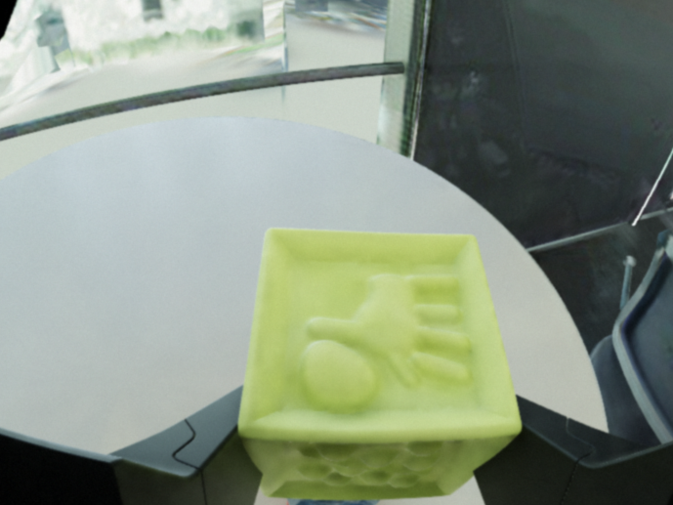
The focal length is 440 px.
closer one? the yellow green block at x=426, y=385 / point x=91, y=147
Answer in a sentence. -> Checking the yellow green block at x=426, y=385 against point x=91, y=147, the one with less depth is the yellow green block at x=426, y=385.
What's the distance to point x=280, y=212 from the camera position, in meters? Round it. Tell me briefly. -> Looking through the camera, point x=280, y=212 is about 0.53m away.
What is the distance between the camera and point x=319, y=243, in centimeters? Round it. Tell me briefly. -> The distance from the camera to point x=319, y=243 is 11cm.
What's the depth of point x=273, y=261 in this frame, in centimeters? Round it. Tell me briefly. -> From the viewpoint of this photo, point x=273, y=261 is 10cm away.
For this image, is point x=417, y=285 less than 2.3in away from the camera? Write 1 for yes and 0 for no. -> 0
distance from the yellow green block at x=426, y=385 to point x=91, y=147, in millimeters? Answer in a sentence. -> Point x=91, y=147 lies at a distance from the yellow green block at x=426, y=385 of about 699mm.
